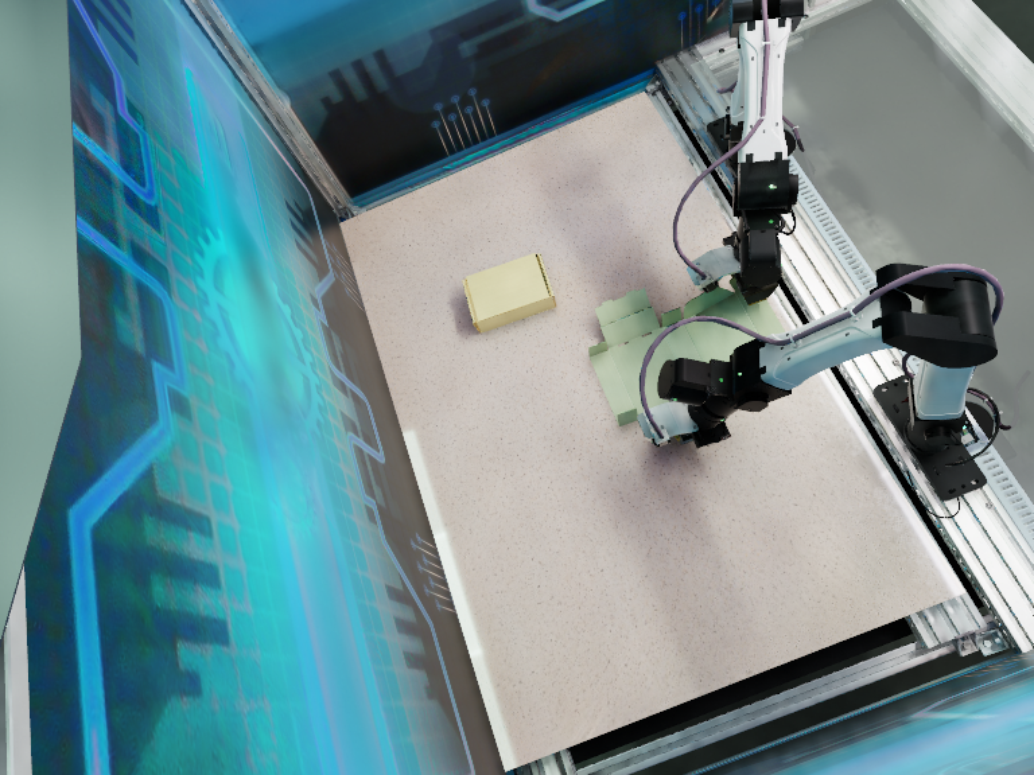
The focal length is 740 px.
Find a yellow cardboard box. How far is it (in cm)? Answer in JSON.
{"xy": [501, 302], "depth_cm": 136.2}
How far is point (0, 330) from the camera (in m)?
0.368
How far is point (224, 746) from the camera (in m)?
0.500
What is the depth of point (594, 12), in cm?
140.5
